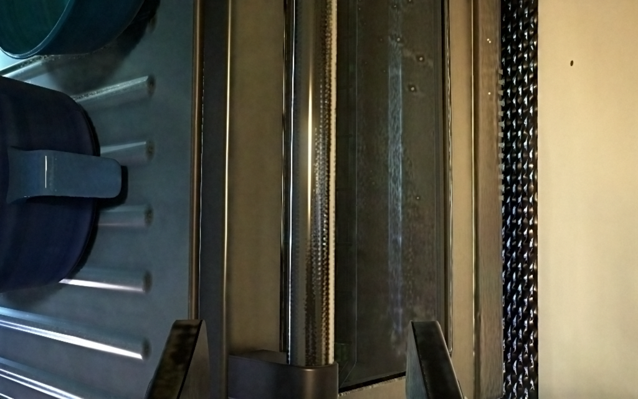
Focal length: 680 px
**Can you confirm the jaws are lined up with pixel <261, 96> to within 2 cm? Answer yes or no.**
no

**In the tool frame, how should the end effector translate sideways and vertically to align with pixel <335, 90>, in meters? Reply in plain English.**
The alignment correction needed for pixel <335, 90> in gripper coordinates is 0.009 m to the right and 0.037 m up.

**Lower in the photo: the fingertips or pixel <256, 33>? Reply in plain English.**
In the photo, the fingertips appear lower than pixel <256, 33>.

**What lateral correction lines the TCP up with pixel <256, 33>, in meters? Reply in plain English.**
Lining my fingers up with pixel <256, 33> takes a sideways move of 0.022 m to the left.

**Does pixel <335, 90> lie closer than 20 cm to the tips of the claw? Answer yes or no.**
yes

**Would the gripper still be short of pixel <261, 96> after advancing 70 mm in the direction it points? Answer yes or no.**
yes

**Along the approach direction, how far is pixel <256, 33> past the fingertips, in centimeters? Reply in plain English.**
In the gripper's forward direction, the gap from the tips to pixel <256, 33> measures 14.6 cm.

